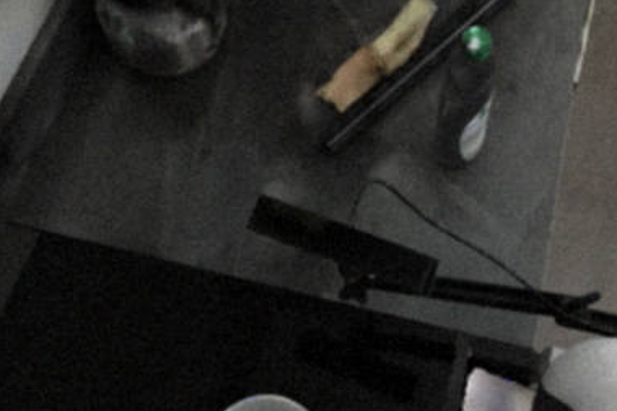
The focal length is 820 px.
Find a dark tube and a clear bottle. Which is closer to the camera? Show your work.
Dark tube: at (482, 13), depth ≈ 111.6 cm
Clear bottle: at (469, 108), depth ≈ 89.0 cm
Compare the depths: 89.0 < 111.6
Closer: clear bottle
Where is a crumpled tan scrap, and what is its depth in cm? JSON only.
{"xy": [391, 49], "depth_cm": 109.5}
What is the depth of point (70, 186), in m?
1.010
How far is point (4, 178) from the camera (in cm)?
97.2
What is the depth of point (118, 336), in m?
0.918
